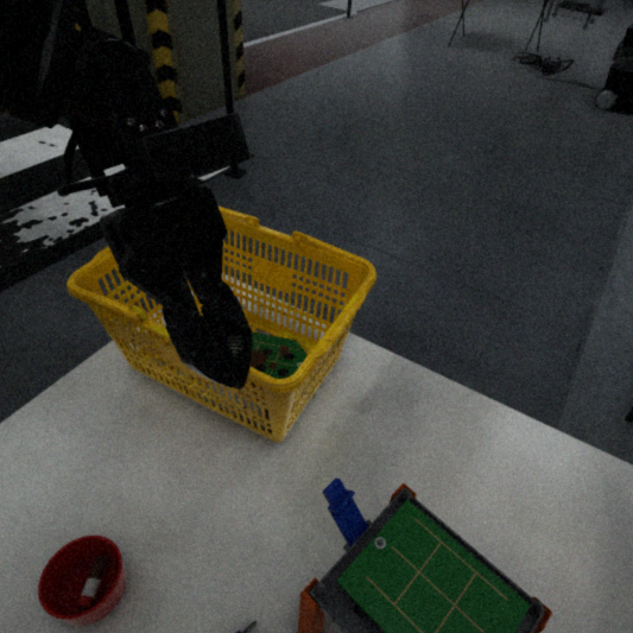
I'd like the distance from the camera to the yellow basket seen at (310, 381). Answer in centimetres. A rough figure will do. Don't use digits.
Sixty-six centimetres.
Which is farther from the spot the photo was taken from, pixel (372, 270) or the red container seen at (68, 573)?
Pixel (372, 270).
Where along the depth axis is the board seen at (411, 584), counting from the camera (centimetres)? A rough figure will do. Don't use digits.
Forty-one centimetres.
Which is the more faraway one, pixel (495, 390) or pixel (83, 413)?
Pixel (495, 390).
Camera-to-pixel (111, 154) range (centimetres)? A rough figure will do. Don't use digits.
Forty-one centimetres.
